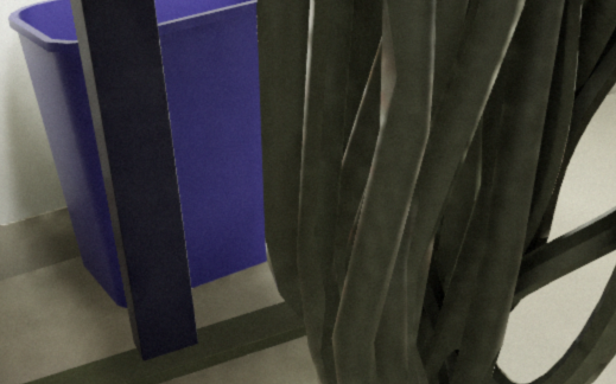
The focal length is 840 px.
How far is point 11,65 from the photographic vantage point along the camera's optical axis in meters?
1.32

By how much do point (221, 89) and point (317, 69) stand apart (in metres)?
1.15

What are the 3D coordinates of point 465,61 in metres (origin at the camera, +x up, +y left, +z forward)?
(0.013, -0.015, 0.090)

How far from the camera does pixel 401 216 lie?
0.09 meters

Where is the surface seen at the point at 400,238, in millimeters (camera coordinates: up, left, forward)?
(-5, -10, 93)

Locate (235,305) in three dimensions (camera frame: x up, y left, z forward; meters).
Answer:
(-0.182, 0.117, 1.337)

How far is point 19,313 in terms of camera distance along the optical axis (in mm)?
1325

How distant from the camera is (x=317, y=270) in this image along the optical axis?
0.11 meters

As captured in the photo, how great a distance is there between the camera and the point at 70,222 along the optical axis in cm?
145.4

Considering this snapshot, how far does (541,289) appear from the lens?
1361 mm

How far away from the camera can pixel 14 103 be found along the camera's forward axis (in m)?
1.34

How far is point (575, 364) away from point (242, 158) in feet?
3.96

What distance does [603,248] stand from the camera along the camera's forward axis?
11.4 cm

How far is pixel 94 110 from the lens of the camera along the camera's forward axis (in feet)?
3.17
